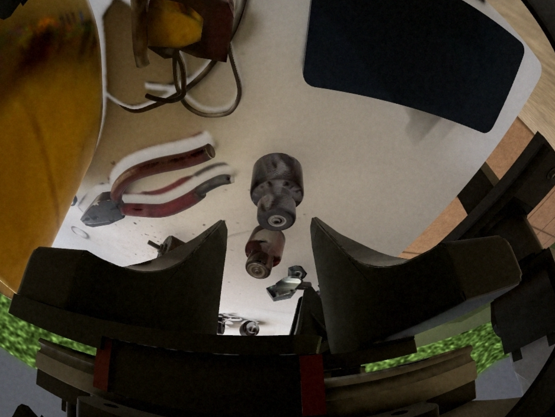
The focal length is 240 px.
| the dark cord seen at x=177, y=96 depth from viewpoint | 131 mm |
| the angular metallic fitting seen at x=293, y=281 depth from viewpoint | 281 mm |
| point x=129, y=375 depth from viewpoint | 23 mm |
